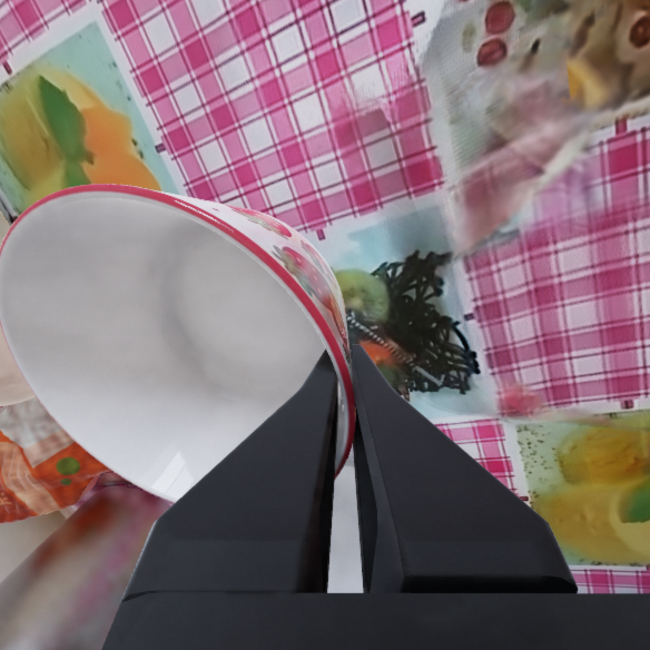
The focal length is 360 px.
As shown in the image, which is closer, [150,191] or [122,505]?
[150,191]

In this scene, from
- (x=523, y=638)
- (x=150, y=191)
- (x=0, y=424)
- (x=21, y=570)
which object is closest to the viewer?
(x=523, y=638)

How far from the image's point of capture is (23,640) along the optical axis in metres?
0.226

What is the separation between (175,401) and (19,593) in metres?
0.213

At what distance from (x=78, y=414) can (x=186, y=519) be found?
0.118 meters

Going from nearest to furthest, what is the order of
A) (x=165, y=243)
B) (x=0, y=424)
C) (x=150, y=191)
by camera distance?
(x=150, y=191), (x=165, y=243), (x=0, y=424)

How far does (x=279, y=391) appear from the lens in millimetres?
164

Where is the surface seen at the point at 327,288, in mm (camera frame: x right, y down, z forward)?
(1, -11, 107)

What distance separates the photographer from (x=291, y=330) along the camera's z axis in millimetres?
154

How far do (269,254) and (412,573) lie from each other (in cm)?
6.3

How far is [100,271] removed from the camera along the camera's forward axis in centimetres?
13.1

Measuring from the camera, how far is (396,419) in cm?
6.8

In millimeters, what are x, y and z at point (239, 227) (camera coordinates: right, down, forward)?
(-19, -22, 83)

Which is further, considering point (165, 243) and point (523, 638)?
point (165, 243)

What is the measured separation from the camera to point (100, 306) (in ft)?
0.458

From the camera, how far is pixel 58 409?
0.133 m

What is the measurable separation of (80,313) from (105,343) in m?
0.016

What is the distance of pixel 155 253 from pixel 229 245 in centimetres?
2.9

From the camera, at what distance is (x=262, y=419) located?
0.159 m

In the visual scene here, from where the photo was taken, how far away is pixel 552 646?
3.4 cm

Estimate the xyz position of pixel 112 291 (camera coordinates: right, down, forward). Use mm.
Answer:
(-80, -13, 141)

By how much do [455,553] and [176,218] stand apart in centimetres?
12.6

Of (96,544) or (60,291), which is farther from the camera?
(96,544)
